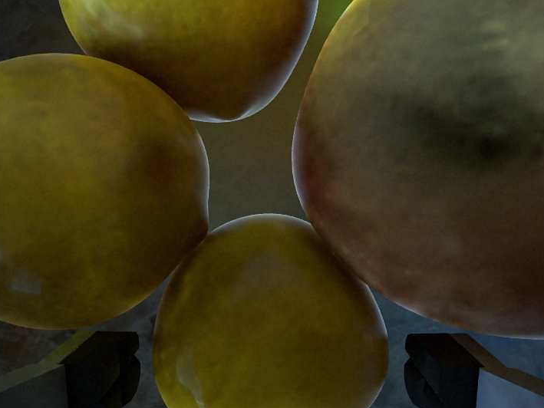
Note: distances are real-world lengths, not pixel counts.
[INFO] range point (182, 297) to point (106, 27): 6 centimeters
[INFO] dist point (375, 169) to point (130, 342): 7 centimeters
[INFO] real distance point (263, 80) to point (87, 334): 8 centimeters
